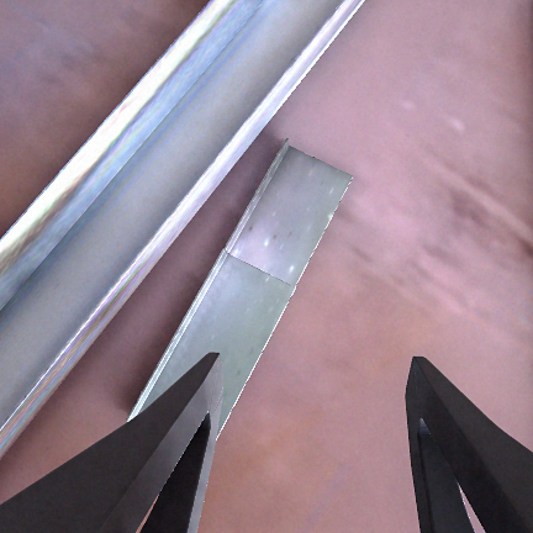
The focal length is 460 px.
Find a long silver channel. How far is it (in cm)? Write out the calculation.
Pixel: (66, 289)
Edge pixels: (26, 210), (131, 294)
Size in the image = √((131 − 26)² + (294 − 210)²) = 134 px
Physical size ≈ 5.0 cm
Distance = focal length × physical size ÷ size in the image = 460 × 5.0 ÷ 134 = 17.2 cm
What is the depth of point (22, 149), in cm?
20.4
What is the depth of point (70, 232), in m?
0.195
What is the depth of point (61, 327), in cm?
18.6
